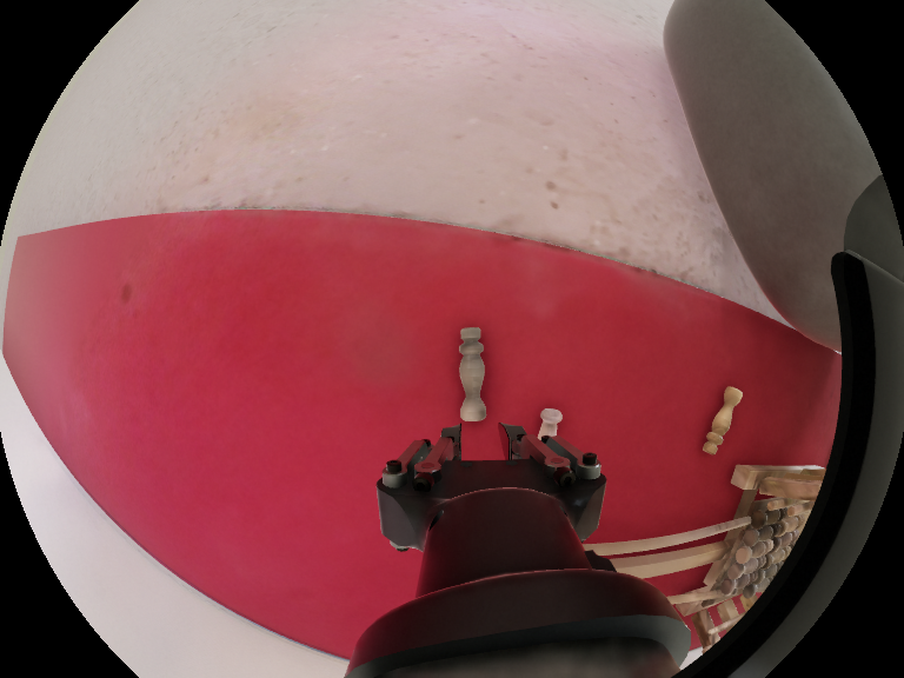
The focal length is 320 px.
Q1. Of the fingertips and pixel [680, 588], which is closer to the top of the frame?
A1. The fingertips are closer to the top edge than pixel [680, 588].

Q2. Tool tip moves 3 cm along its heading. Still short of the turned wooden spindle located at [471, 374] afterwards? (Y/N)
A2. N.

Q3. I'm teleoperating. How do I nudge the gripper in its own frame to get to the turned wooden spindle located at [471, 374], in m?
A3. In the end effector's own frame, reaching the turned wooden spindle located at [471, 374] takes a move of 0.006 m to the left, 0.036 m up and 0.018 m forward.

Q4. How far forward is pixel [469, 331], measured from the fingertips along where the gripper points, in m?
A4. Along the gripper's pointing direction, pixel [469, 331] lies ahead of the fingertips by 0.023 m.

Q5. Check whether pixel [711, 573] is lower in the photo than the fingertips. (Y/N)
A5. Y.

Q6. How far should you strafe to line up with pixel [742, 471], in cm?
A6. Laterally, pixel [742, 471] lies away from the gripper tips by 31.1 cm to the right.

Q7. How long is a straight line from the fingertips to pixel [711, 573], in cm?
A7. From the fingertips, the distance to pixel [711, 573] comes to 41.2 cm.

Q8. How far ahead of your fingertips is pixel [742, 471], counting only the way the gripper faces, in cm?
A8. The fingertips would draw level with pixel [742, 471] after a forward move of 1.3 cm.

